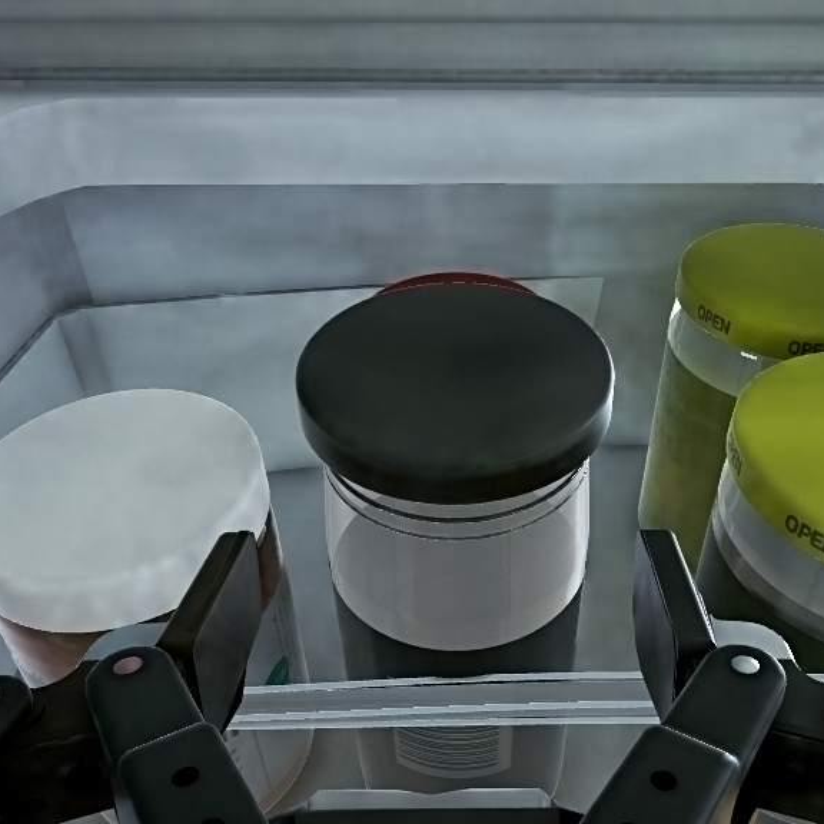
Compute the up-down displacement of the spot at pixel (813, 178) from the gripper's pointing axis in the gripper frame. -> 6.3 cm up
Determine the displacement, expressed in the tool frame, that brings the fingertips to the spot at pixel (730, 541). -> 7.5 cm right / 2.7 cm down / 4.4 cm forward
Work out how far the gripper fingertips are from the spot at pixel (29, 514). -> 10.2 cm
